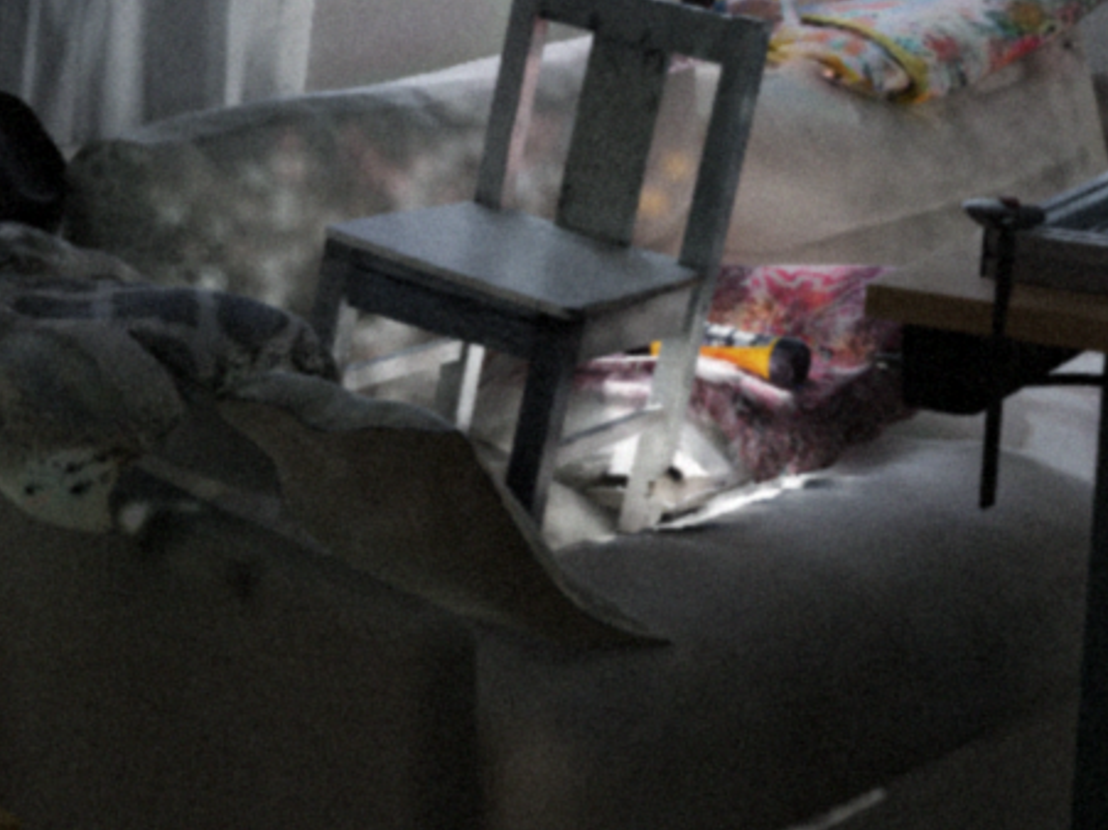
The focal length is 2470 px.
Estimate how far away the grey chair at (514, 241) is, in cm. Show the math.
Real span ≈ 30.8 cm
Endpoints: (395, 213), (714, 289)
Span in pixels = √((714 − 395)² + (289 − 213)²) = 328 px
Depth = focal length × real span / span in pixels = 2470 × 30.8 / 328 = 231.9 cm
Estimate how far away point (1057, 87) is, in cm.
339.7
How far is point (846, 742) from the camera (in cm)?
210.8
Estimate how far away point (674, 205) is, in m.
2.92
